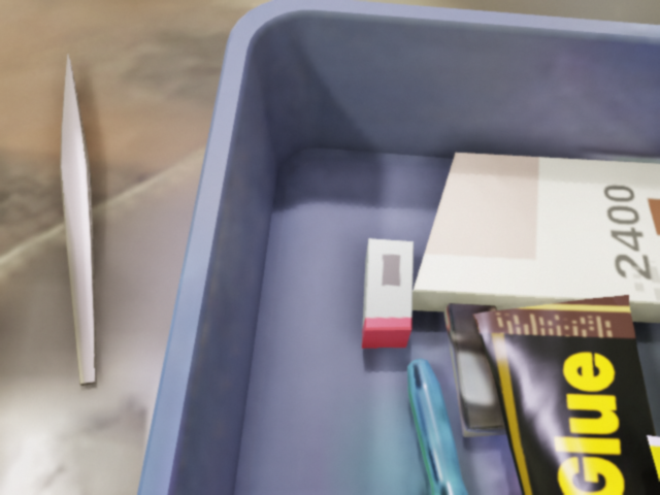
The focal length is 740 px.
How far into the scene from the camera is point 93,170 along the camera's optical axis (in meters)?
0.270

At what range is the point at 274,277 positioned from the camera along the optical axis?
0.248m

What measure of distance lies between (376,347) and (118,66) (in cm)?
15.7

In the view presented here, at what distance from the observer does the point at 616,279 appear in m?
0.236

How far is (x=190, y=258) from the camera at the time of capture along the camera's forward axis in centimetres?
18.1

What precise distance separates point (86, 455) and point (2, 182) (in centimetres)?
10.8

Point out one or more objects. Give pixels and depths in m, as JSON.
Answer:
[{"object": "silver tweezers", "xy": [73, 145], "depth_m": 0.265}]

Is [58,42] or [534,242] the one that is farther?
[58,42]

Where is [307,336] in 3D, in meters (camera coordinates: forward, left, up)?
(0.238, 0.007, -0.029)

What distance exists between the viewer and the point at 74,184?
0.258m

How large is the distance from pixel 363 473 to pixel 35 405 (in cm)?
10.2

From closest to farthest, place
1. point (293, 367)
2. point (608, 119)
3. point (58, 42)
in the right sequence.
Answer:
point (293, 367) < point (608, 119) < point (58, 42)

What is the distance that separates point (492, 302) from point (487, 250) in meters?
0.017

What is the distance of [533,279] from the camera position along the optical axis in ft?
0.771

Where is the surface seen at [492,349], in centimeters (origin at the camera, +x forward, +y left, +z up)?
(22.5, -5.0, -3.1)

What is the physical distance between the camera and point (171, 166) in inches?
10.74

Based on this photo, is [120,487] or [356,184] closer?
[120,487]

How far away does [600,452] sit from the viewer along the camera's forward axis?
0.202 meters
